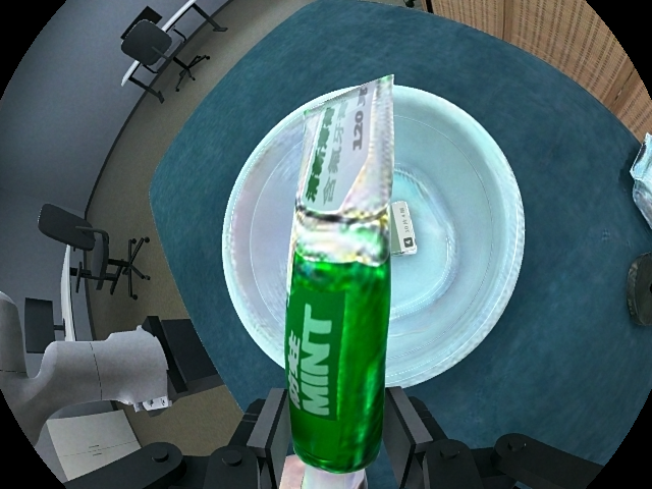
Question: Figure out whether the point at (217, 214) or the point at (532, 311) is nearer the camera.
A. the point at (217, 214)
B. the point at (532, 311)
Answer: B.

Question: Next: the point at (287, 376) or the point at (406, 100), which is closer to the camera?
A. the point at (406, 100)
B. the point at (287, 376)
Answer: B.

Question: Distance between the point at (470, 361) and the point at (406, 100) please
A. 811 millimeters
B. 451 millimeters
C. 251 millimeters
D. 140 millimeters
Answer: C.

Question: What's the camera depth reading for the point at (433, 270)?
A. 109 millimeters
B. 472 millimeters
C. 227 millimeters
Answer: C.

